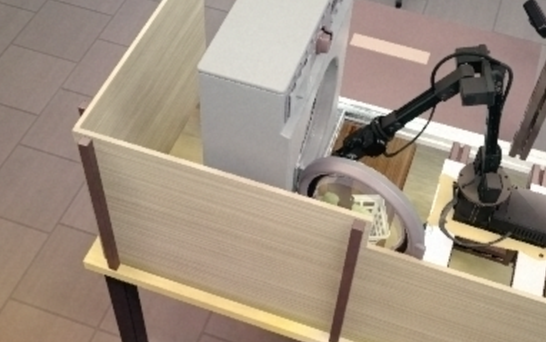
> quick check: the washing machine dial at (x=326, y=35) or the point at (x=352, y=95) closer to cam?
washing machine dial at (x=326, y=35)
> If I'm looking through this camera, how far away is the point at (x=356, y=89)? [m] Digits only.
2.02
> Find how much deeper the point at (x=83, y=49) is than the point at (x=443, y=213) in this image. [m] Digits only.
1.70
> For this image, determine the depth of the point at (x=106, y=292). [m] Digits only.
2.45
> Which has the lower depth value, the point at (x=70, y=110) or the point at (x=106, y=238)?
point at (x=106, y=238)
> Taking depth into account, what's the distance between the point at (x=443, y=213) and the washing machine dial at (x=326, y=35)? [m] Digits only.
0.41
